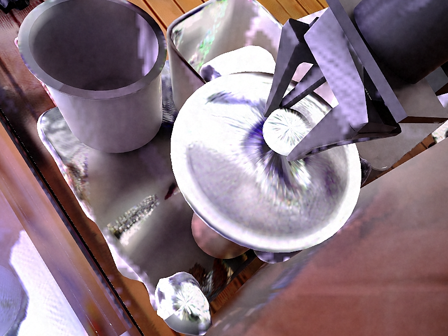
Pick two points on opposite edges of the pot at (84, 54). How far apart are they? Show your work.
True span ~ 18.4 cm
Edges: (54, 100), (159, 27)
Apparent span = sqrt((159 - 54)**2 + (100 - 27)**2) = 128 px
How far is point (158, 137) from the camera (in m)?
0.584
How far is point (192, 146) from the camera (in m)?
0.257
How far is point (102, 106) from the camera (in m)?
0.414
